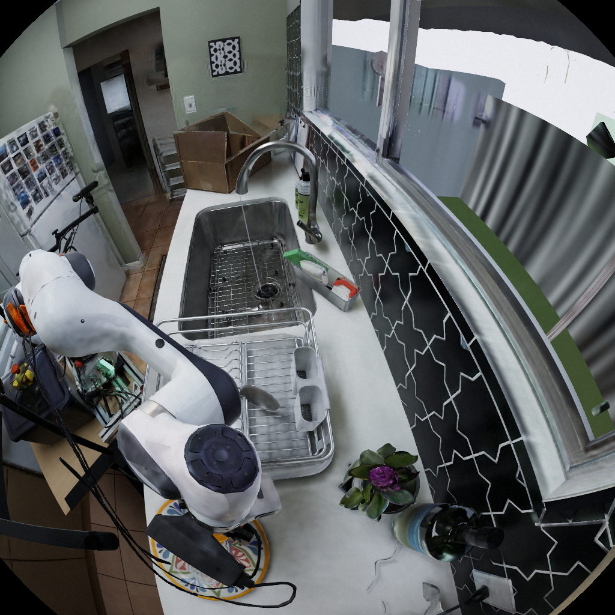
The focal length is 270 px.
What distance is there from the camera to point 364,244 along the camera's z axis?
70.6 cm

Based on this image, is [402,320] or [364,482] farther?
[402,320]

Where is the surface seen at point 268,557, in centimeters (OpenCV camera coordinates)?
(-7.7, 49.2, 37.4)

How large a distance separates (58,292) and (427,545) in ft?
2.065

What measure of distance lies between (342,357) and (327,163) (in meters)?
0.683

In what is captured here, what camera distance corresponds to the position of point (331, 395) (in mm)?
619

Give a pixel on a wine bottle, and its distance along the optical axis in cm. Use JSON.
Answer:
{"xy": [441, 542], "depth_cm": 25.7}

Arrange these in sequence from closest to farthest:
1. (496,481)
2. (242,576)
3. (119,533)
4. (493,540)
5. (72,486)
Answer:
(493,540), (242,576), (496,481), (72,486), (119,533)

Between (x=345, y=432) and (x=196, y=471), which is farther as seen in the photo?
(x=345, y=432)

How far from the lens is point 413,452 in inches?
20.68

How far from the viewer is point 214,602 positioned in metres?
0.301

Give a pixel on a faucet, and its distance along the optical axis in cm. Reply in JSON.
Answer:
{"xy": [248, 164], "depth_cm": 69.6}

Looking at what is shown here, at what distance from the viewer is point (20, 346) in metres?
0.799

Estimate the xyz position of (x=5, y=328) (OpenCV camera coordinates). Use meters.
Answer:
(-1.472, 0.104, 0.732)

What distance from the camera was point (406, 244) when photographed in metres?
0.484

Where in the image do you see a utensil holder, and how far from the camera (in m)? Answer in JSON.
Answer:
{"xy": [310, 368], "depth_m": 0.571}

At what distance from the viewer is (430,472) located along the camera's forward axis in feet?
1.529

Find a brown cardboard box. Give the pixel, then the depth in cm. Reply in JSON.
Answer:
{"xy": [197, 156], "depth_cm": 109.3}

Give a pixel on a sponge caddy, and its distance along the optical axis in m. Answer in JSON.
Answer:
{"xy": [346, 305], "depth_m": 0.738}

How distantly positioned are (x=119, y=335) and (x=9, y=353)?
1.223 meters

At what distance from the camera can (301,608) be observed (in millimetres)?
307

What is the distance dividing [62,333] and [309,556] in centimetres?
58.4

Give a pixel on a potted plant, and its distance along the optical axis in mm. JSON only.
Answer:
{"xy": [381, 492], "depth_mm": 346}
